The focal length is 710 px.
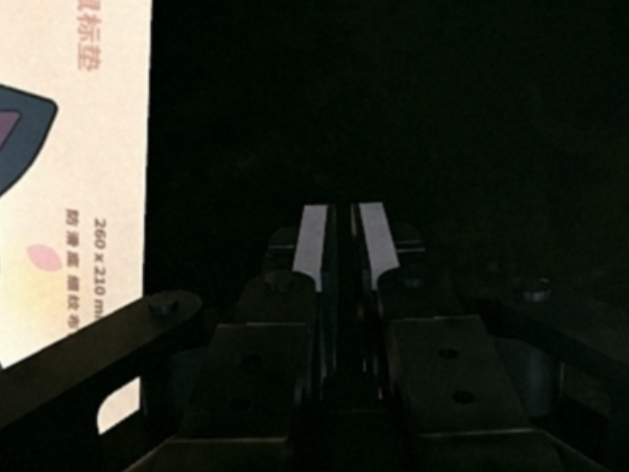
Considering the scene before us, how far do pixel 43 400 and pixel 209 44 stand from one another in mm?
164

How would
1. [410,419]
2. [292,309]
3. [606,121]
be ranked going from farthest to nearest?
[606,121], [292,309], [410,419]

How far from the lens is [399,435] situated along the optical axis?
0.083 metres

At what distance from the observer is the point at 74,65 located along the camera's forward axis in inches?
9.21

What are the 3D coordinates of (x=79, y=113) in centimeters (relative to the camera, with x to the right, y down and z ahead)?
(-8.0, -4.2, 24.0)

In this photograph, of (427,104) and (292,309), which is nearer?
(292,309)

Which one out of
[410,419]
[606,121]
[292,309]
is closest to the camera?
[410,419]

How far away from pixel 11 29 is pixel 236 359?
0.187m

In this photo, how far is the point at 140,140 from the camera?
0.243m

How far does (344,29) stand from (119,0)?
0.073 meters

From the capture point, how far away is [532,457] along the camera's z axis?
0.066 metres

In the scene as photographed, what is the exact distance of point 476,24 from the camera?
0.225 m

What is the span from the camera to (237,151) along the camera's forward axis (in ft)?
0.805

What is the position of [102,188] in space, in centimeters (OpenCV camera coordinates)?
(-7.5, -1.7, 25.0)

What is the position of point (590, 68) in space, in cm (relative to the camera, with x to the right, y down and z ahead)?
(9.0, -5.5, 22.8)

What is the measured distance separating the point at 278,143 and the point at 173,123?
0.121 ft

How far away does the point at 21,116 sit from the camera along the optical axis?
242 millimetres

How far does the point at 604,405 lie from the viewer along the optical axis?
10.90 inches

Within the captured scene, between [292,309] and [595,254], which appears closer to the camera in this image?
[292,309]

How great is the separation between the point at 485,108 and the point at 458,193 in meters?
0.031

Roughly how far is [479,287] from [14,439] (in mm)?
198

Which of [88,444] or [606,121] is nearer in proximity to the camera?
[88,444]

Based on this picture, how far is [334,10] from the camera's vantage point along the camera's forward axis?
0.226 meters
